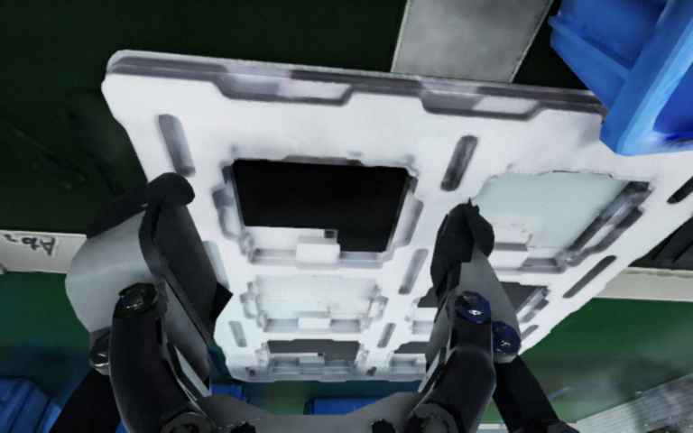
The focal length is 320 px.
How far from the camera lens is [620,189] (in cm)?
17.0

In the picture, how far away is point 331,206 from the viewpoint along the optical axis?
0.165 meters

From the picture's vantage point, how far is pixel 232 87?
4.65 inches

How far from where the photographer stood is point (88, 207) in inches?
6.66

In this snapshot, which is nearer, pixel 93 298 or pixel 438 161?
pixel 93 298

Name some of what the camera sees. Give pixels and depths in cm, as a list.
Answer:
- flat black panel (316, 192): 15.8 cm

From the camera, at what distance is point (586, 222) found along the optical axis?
188 mm

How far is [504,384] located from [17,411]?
1.571ft

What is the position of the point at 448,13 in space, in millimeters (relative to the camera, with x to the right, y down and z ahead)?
(36, -72, 111)

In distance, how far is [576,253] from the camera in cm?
20.0

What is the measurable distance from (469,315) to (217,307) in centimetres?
8.9

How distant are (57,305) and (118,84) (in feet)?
0.720

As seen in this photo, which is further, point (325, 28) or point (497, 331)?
point (325, 28)

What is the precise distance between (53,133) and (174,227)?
101 millimetres

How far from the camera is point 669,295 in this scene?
257mm

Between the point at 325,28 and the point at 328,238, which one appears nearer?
the point at 325,28

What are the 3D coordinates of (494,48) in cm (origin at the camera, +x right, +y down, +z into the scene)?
(5.6, -6.4, 12.0)

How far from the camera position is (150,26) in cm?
11.1
